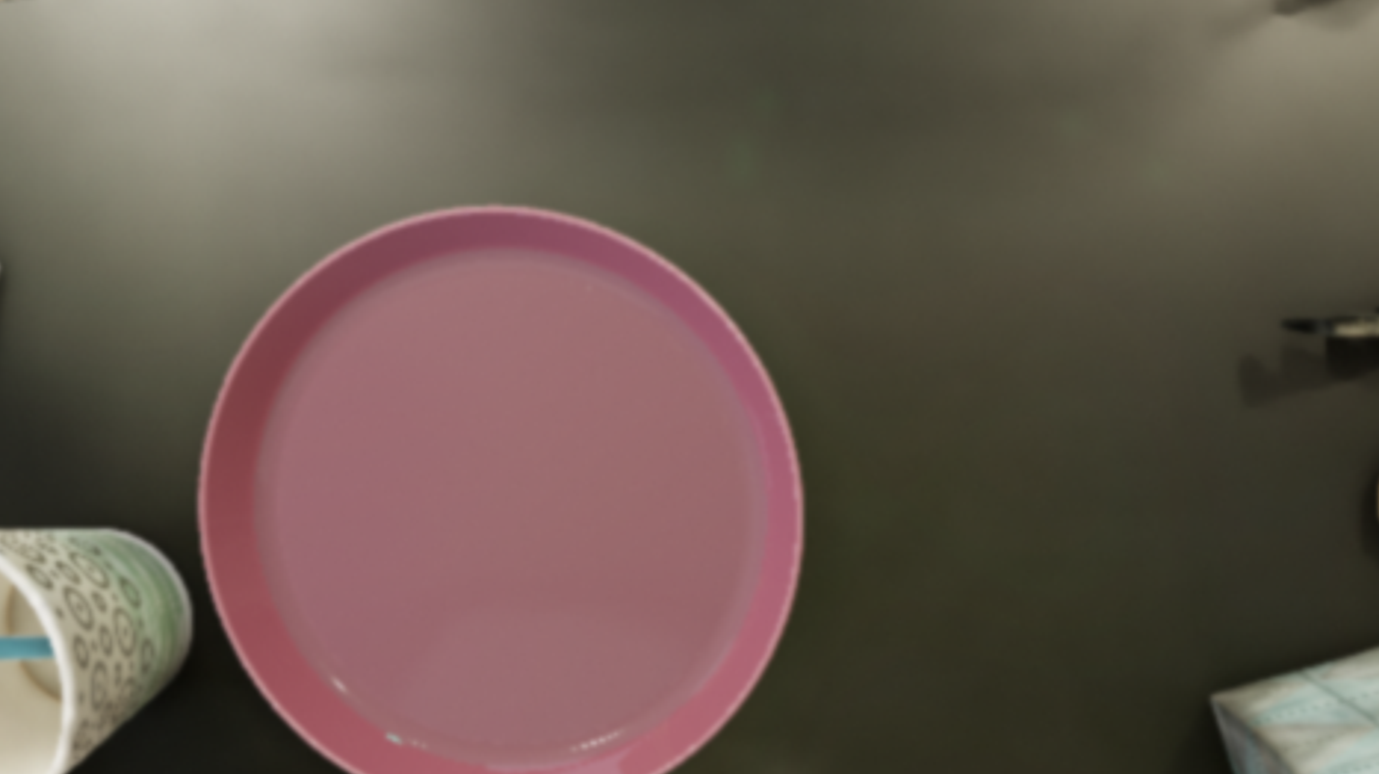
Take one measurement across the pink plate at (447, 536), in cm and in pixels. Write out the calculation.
Physical size: about 18.9 cm
Opposite edges: (197, 512), (803, 512)
Size in pixels = 803 - 197 = 606 px
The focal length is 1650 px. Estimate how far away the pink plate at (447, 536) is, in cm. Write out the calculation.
Distance from the camera = focal length * physical size / size in pixels = 1650 * 18.9 / 606 = 51.5 cm
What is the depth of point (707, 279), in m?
0.51
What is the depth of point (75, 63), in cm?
51.8
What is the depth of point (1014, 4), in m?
0.48
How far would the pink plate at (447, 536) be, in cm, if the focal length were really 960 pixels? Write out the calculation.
Distance from the camera = focal length * physical size / size in pixels = 960 * 18.9 / 606 = 29.9 cm
